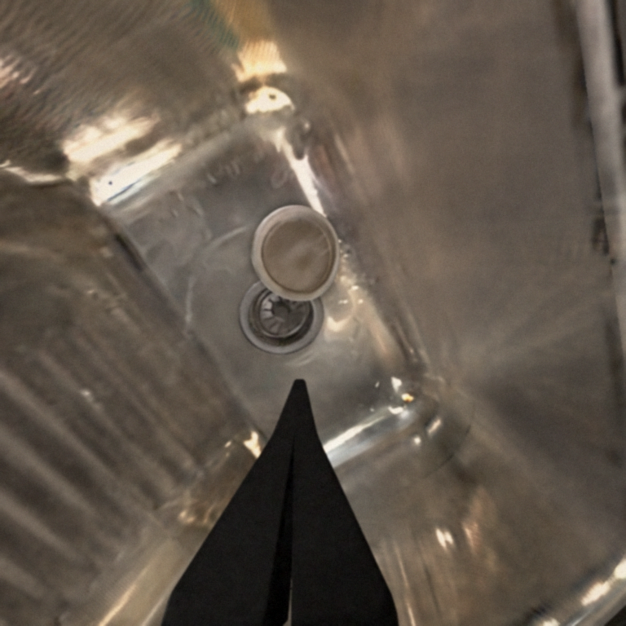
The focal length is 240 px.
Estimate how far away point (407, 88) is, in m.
0.128
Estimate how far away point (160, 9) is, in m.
0.133
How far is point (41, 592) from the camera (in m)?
0.169
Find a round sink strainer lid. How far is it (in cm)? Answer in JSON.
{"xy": [306, 254], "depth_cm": 25.8}
